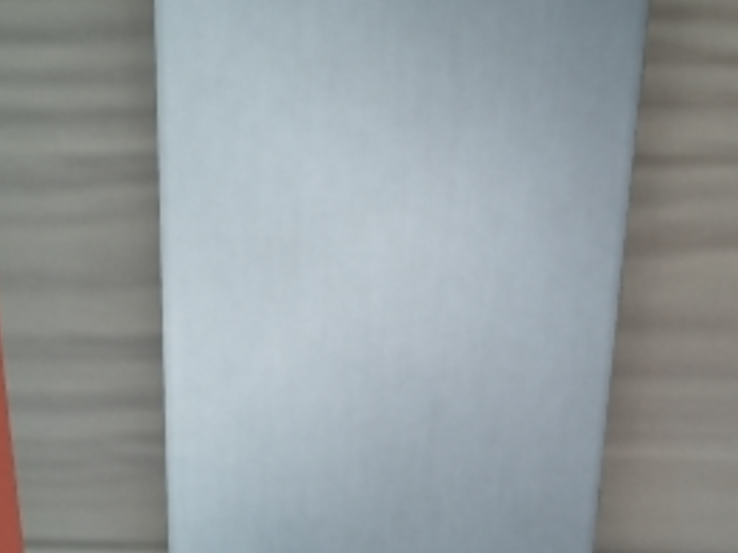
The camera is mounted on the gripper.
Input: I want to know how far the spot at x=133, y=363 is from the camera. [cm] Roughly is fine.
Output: 17 cm
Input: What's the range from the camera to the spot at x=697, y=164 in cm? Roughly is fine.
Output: 16 cm
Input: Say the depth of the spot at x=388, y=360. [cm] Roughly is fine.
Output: 17 cm
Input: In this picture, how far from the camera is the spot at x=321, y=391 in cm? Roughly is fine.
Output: 17 cm
